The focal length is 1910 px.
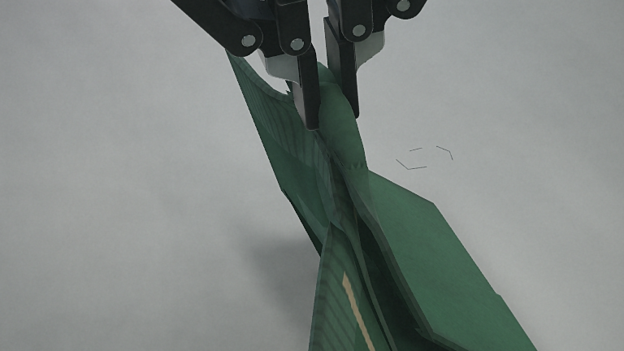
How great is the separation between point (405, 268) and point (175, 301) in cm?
11.4

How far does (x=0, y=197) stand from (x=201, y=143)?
0.11 meters

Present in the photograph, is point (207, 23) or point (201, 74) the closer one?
point (207, 23)

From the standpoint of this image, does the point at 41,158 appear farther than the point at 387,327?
Yes

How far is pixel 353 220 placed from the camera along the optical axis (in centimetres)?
72.6

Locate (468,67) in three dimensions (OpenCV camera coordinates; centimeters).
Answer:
(8.6, -5.9, 104.5)

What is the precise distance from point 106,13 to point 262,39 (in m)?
0.38

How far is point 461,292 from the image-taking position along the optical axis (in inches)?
32.61

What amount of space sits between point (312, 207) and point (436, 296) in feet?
0.21

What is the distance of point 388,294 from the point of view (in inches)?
32.22

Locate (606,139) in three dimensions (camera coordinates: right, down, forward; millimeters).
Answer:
(153, -19, 993)

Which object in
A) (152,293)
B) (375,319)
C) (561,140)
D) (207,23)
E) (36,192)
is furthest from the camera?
(561,140)

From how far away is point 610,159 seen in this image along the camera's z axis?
0.98 m

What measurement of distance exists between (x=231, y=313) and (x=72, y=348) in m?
0.07

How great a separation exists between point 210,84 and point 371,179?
168 mm

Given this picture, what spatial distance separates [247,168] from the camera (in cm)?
94.9

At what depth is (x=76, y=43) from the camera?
1039 millimetres

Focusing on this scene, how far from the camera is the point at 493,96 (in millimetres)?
1021

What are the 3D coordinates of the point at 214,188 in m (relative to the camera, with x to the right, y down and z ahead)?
(-0.048, 0.006, 0.933)

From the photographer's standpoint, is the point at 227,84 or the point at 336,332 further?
the point at 227,84

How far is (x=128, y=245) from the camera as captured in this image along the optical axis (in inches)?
35.00

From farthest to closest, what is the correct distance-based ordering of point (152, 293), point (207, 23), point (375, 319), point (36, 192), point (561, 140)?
point (561, 140)
point (36, 192)
point (152, 293)
point (375, 319)
point (207, 23)

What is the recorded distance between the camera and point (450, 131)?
99.0cm
